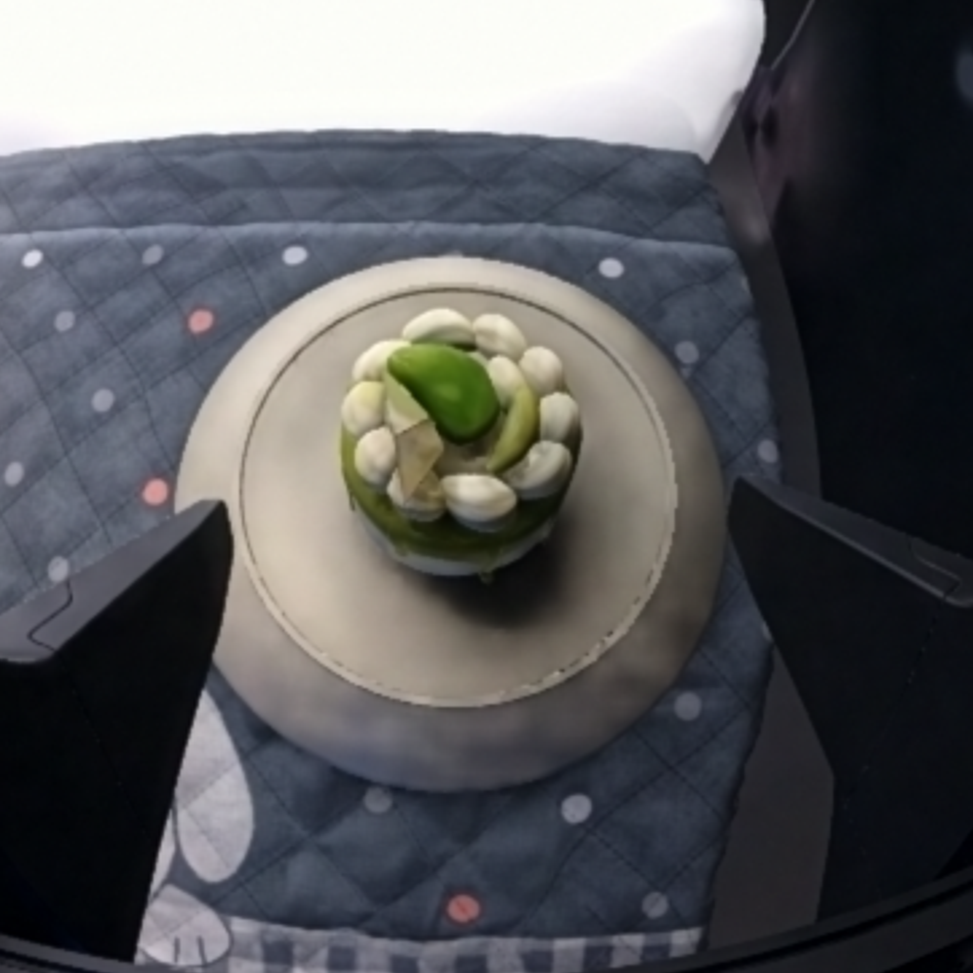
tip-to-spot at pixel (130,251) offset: left 137 mm, up 21 mm and forward 193 mm
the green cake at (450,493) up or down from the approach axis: down
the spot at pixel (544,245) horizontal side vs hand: right
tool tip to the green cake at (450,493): 47 mm
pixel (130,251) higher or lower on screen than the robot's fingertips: higher
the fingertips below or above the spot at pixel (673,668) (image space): above
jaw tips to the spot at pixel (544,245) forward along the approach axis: 186 mm
